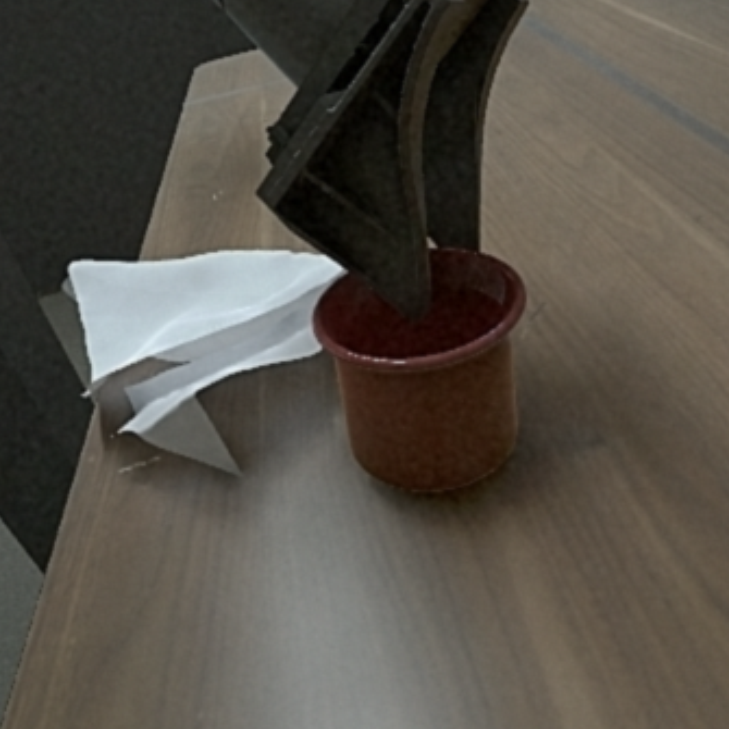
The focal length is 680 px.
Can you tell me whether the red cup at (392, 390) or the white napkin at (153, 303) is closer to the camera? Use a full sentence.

Of the white napkin at (153, 303) and the red cup at (392, 390), the one nearer the lens is the red cup.

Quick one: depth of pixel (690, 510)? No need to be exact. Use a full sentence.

Measured from the camera, pixel (690, 510) is 29 cm away.

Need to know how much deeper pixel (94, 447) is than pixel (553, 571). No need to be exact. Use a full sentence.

The additional distance from the camera to pixel (94, 447), beyond pixel (553, 571), is 11 cm.

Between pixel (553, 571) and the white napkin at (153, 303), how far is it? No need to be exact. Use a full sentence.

The estimated distance from pixel (553, 571) to the white napkin at (153, 303) is 33 cm.

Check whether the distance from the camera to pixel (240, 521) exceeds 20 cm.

yes

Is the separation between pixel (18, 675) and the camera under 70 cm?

yes

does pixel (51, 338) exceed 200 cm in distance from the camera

no

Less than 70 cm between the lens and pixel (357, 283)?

yes

